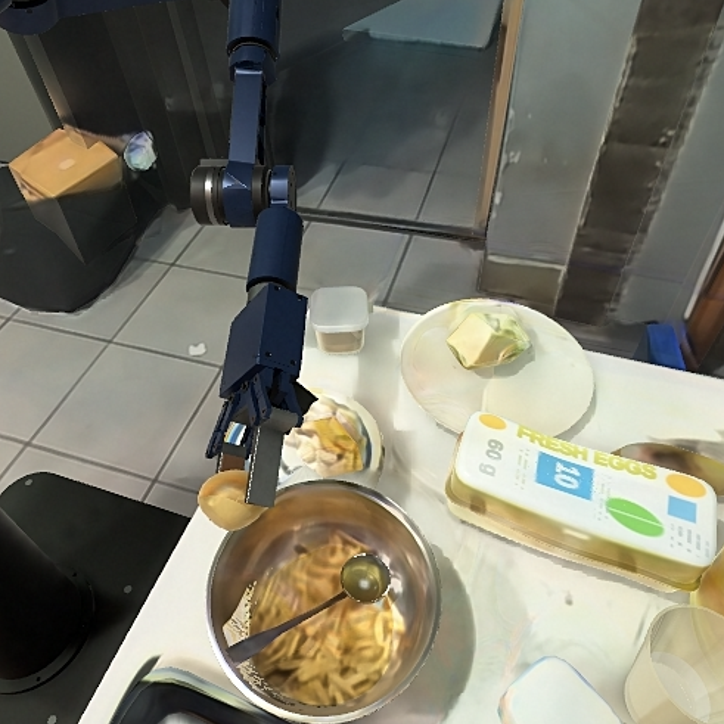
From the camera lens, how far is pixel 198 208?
596 millimetres

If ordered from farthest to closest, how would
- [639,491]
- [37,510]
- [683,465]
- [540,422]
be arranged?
[37,510] → [540,422] → [683,465] → [639,491]

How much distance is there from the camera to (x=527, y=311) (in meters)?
0.867

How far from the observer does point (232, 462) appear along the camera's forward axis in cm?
50.0

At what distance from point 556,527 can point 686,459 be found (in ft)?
0.679

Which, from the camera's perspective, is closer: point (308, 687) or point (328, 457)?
point (308, 687)

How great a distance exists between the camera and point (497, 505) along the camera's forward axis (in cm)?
61.0

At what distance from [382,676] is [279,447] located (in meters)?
0.264

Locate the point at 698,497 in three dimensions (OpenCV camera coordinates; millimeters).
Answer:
(326, 131, 589)

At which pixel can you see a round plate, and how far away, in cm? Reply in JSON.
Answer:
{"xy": [314, 440], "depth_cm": 74.0}

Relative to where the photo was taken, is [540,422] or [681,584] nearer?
[681,584]

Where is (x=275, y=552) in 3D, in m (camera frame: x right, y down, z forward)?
(-0.093, 0.202, 0.637)

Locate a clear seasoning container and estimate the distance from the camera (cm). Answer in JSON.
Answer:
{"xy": [342, 317], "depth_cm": 80.6}

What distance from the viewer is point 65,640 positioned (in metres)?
0.920

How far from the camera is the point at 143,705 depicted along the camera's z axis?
554 mm

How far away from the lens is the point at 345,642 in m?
0.583

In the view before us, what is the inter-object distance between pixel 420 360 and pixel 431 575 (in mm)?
330

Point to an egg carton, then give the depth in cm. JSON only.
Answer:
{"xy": [634, 534], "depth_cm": 56.8}

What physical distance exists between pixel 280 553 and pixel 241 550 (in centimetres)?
5.5

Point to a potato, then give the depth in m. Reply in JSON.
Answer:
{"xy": [229, 490], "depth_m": 0.432}

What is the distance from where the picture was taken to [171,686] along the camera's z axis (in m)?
0.563
